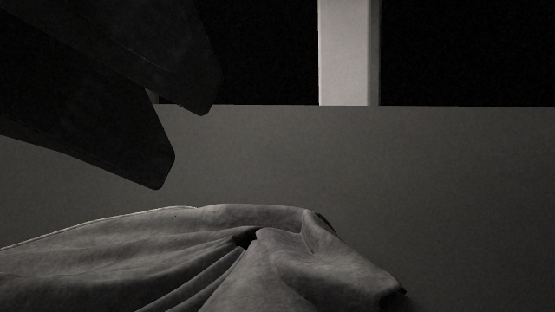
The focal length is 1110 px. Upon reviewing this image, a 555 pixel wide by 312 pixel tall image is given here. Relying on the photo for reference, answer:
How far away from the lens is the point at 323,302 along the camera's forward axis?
434 millimetres

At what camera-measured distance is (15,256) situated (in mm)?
501

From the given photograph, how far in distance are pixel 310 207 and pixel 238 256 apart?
0.323 ft

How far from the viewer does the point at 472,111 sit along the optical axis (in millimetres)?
707

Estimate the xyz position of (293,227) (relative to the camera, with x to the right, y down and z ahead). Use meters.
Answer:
(0.007, 0.033, 0.503)

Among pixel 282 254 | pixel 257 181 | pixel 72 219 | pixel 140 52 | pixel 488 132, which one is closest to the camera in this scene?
pixel 140 52

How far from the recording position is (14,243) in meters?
0.533

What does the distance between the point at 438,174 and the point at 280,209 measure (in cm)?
13.1

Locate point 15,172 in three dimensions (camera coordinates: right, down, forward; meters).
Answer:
(-0.148, 0.009, 0.624)

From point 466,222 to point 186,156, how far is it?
0.179 meters

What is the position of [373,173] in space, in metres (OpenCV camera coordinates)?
(0.053, 0.010, 0.608)

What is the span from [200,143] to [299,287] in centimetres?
23.9

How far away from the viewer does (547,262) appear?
50.0 cm

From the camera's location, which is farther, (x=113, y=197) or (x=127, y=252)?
(x=113, y=197)

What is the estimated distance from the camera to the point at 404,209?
0.561m

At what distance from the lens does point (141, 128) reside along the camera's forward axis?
306 millimetres

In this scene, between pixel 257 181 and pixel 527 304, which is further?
pixel 257 181

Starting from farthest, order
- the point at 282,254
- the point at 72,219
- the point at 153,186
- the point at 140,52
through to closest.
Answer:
the point at 72,219
the point at 282,254
the point at 153,186
the point at 140,52

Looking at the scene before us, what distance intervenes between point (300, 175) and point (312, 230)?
0.137m

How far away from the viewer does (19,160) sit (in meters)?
0.642

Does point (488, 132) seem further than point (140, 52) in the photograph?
Yes

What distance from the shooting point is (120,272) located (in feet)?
1.478

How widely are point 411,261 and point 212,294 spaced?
4.25 inches
